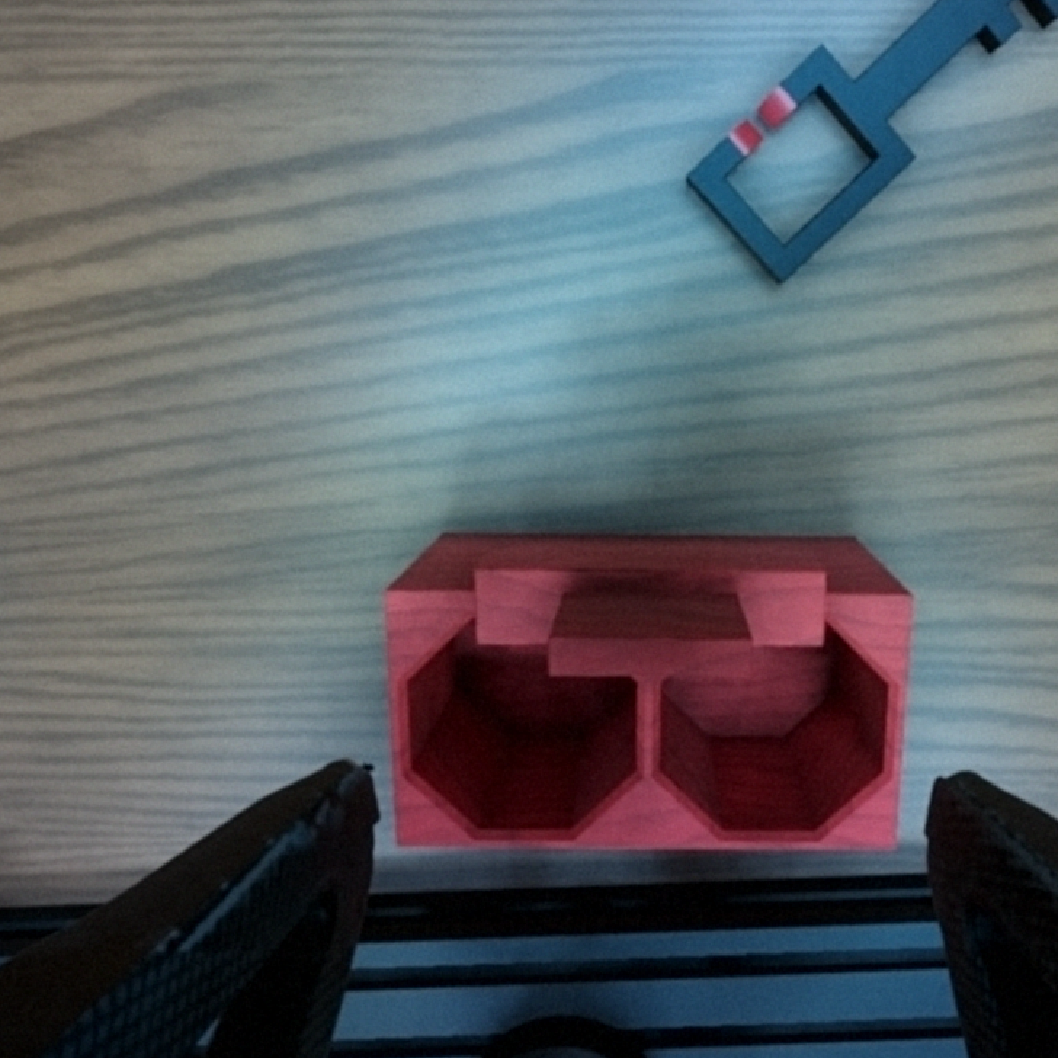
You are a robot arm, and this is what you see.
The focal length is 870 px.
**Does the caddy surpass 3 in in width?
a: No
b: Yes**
a

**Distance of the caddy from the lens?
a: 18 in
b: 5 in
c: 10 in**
b

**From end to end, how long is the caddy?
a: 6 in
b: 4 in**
b

